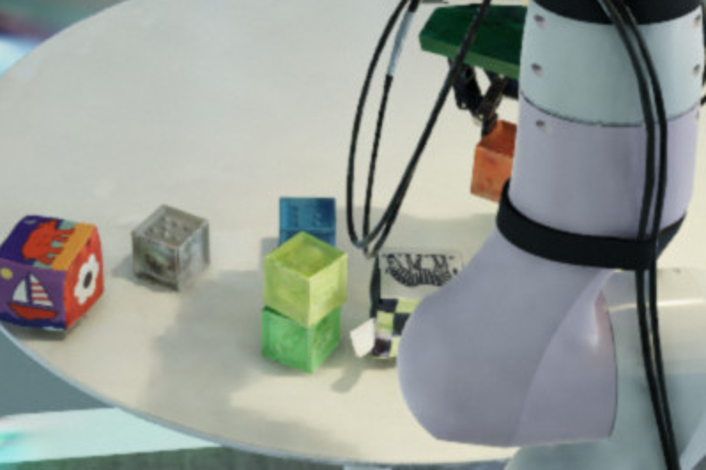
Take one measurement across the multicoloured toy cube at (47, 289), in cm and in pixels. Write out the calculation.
Actual size ≈ 10.7 cm
Endpoints: (47, 217), (47, 330)
Size in pixels = 330 - 217 = 113 px
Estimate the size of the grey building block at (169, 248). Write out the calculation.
Actual size ≈ 7.5 cm
Endpoints: (157, 284), (183, 212)
Size in pixels = sqrt((183 - 157)^2 + (284 - 212)^2) = 77 px
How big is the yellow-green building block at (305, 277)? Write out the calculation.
Actual size ≈ 7.5 cm
Endpoints: (286, 316), (323, 242)
Size in pixels = sqrt((323 - 286)^2 + (316 - 242)^2) = 83 px
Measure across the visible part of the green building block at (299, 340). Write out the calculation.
Actual size ≈ 7.5 cm
Endpoints: (262, 340), (339, 340)
Size in pixels = 339 - 262 = 77 px
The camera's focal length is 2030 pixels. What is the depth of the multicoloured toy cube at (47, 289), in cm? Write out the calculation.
Distance from the camera = focal length * actual size / size in pixels = 2030 * 10.7 / 113 = 192.2 cm
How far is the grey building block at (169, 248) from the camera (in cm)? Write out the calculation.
Distance from the camera = focal length * actual size / size in pixels = 2030 * 7.5 / 77 = 197.7 cm
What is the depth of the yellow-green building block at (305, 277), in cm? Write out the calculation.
Distance from the camera = focal length * actual size / size in pixels = 2030 * 7.5 / 83 = 183.4 cm
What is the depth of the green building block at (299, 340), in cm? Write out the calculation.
Distance from the camera = focal length * actual size / size in pixels = 2030 * 7.5 / 77 = 197.7 cm
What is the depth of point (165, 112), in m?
2.24
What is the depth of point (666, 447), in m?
1.30
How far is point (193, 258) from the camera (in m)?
1.97
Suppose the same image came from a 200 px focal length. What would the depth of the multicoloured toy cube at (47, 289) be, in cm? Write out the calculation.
Distance from the camera = focal length * actual size / size in pixels = 200 * 10.7 / 113 = 18.9 cm
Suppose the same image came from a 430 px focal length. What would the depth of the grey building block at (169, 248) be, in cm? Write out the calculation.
Distance from the camera = focal length * actual size / size in pixels = 430 * 7.5 / 77 = 41.9 cm
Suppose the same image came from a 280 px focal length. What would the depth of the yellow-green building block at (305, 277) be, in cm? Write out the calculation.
Distance from the camera = focal length * actual size / size in pixels = 280 * 7.5 / 83 = 25.3 cm
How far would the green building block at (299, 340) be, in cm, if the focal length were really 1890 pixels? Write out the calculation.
Distance from the camera = focal length * actual size / size in pixels = 1890 * 7.5 / 77 = 184.1 cm
